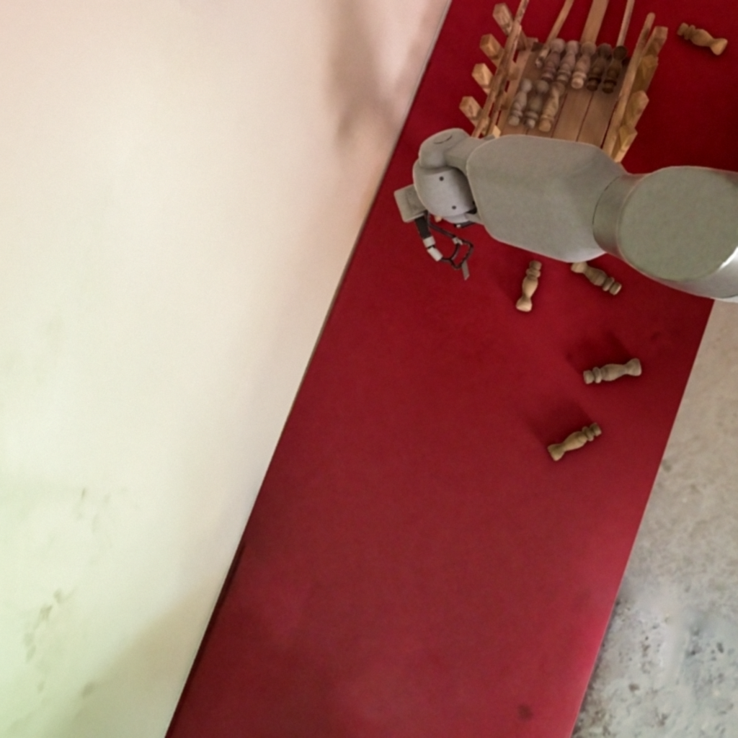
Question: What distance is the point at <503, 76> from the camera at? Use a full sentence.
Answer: The z-distance from the camera to the point at <503, 76> is 109.0 centimetres.

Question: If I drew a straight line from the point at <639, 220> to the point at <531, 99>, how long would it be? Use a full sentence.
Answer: The segment joining the point at <639, 220> and the point at <531, 99> has a length of 62.8 centimetres.

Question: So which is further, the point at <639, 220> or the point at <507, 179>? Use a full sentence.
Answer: Of the point at <639, 220> and the point at <507, 179>, the more remote from the camera is the point at <507, 179>.

